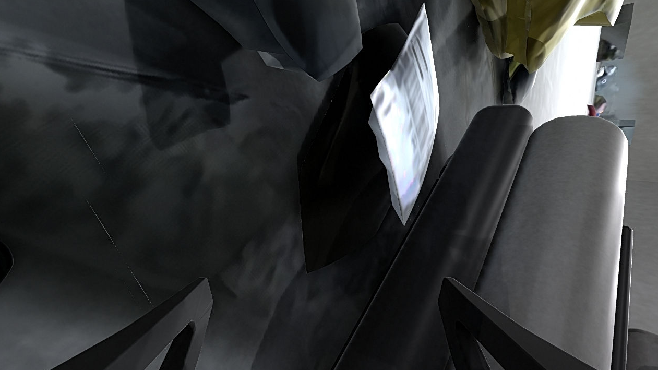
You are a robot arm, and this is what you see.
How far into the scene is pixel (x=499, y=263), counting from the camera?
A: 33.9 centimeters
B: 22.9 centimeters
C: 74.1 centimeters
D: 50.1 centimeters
B
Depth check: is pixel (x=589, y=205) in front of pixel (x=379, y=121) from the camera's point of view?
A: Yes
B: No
B
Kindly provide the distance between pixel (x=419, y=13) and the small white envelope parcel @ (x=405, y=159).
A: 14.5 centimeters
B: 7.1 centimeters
A
